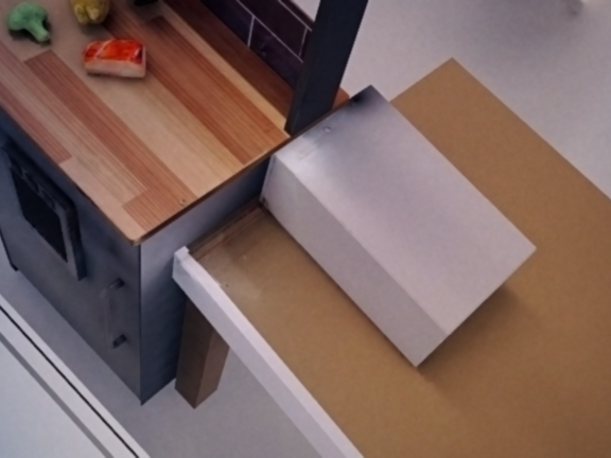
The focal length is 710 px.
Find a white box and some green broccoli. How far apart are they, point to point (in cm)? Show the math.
White box: at (422, 263), depth ~ 74.2 cm
Green broccoli: at (34, 21), depth ~ 70.2 cm
Gap in the image plane ~ 45.3 cm
Depth gap = 74.2 - 70.2 = 4.0 cm
Straight-line distance = sqrt(gap in the image plane**2 + depth gap**2) = sqrt(45.3**2 + 4.0**2) = 45.5 cm
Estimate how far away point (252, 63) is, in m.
0.783
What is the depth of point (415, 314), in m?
0.734
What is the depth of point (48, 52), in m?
0.711
